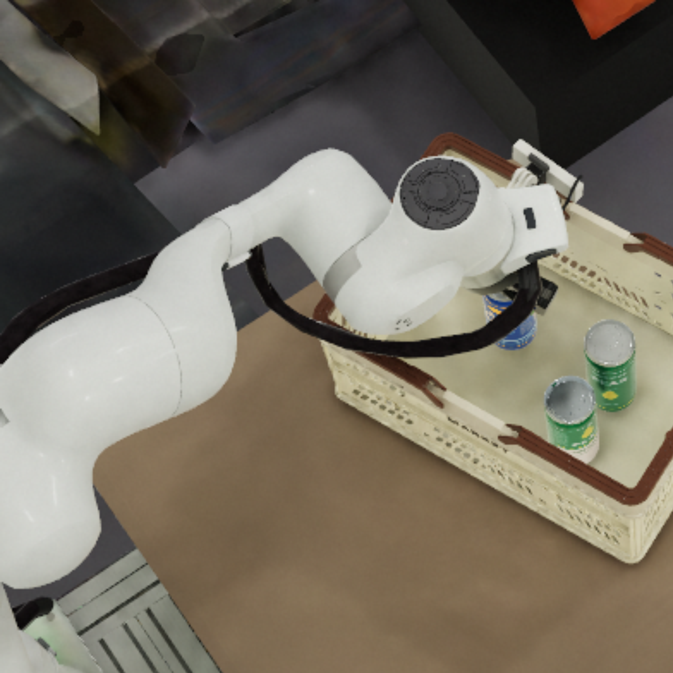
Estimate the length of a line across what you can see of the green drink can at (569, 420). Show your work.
Real size ≈ 5.2 cm
Endpoints: (545, 422), (597, 418)
Size in the image = √((597 - 545)² + (422 - 418)²) = 52 px
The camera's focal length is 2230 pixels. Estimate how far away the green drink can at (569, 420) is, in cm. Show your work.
Distance from the camera = focal length × real size / size in the image = 2230 × 5.2 / 52 = 223.0 cm
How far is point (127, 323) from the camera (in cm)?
180.9
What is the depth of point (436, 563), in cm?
232.8
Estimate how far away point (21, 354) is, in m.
1.798
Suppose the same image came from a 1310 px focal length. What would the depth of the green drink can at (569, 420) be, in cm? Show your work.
Distance from the camera = focal length × real size / size in the image = 1310 × 5.2 / 52 = 131.0 cm
